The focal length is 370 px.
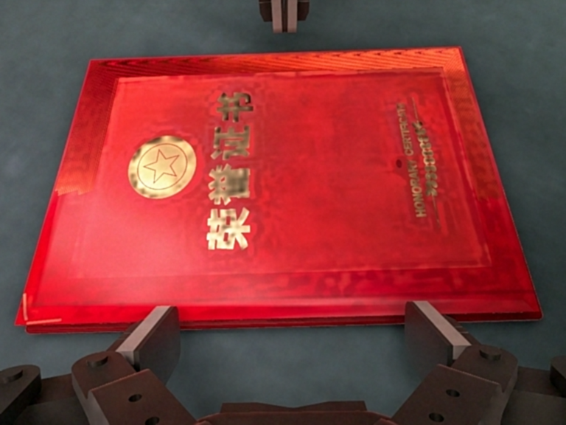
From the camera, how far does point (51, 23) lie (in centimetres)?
24.4

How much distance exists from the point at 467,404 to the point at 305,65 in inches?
7.37

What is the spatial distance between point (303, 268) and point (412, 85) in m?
0.120

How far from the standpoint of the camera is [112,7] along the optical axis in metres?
0.249

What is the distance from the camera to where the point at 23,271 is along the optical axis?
0.175 m

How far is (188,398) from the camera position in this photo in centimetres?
15.1

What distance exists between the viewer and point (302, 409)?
79 mm

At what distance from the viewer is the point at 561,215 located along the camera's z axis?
0.591 feet

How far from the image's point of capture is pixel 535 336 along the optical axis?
0.518 ft

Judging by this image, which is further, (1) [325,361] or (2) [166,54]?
(2) [166,54]

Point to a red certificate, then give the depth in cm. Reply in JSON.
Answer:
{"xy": [310, 173], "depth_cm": 18.3}

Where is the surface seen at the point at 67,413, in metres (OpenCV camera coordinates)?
(-0.052, 0.049, 0.091)

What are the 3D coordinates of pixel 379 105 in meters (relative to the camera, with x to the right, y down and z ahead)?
(0.051, -0.057, 0.199)

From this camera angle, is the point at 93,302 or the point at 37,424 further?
the point at 93,302

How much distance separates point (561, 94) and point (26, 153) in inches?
11.73

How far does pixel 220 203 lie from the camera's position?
0.177 meters

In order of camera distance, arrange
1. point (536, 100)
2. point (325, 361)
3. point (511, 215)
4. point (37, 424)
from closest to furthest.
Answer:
1. point (37, 424)
2. point (325, 361)
3. point (511, 215)
4. point (536, 100)
